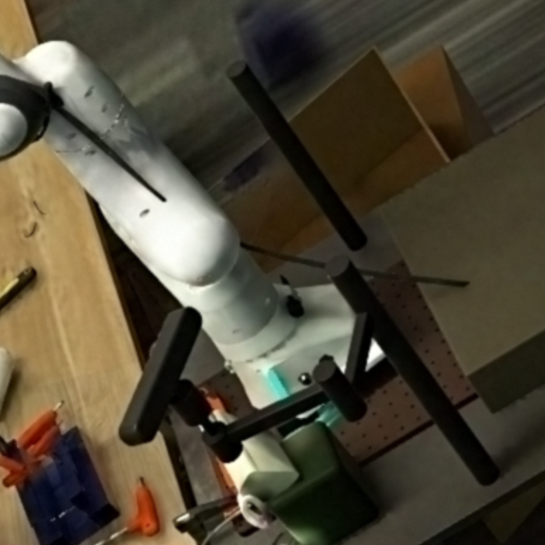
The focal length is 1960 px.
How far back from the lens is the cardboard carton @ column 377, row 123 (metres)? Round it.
3.7 m
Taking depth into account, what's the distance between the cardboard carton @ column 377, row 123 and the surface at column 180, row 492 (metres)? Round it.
1.1 m
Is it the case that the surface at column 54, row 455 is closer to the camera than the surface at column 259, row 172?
Yes
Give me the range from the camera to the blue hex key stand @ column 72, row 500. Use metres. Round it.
2.9 m
